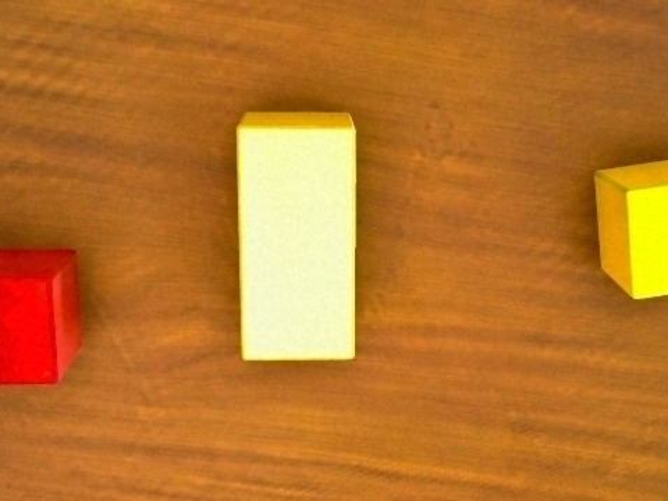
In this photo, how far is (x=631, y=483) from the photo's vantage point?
0.985 ft

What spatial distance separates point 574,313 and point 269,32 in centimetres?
11.8

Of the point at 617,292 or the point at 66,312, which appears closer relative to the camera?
the point at 66,312

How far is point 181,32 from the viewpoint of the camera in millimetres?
262

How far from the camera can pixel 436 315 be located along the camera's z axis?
284mm

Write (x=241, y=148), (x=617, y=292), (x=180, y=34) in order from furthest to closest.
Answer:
(x=617, y=292) → (x=180, y=34) → (x=241, y=148)

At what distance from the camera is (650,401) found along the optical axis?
0.293 metres

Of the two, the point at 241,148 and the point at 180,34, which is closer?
the point at 241,148

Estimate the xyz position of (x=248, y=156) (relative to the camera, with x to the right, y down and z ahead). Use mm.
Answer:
(-21, -23, 242)

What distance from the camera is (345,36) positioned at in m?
0.263

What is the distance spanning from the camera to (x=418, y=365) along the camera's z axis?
0.945 feet

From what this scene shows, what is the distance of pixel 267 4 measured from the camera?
0.855ft

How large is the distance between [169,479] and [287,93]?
0.392ft

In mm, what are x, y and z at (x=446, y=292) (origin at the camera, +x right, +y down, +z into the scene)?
(32, 12, 283)

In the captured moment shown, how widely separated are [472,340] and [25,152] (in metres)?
0.136

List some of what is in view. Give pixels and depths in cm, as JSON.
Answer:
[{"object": "yellow rectangular block", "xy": [299, 248], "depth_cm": 24.8}, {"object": "red rectangular block", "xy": [29, 343], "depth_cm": 25.1}]

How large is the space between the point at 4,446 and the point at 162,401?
1.88 inches

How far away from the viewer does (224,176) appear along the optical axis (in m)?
0.272
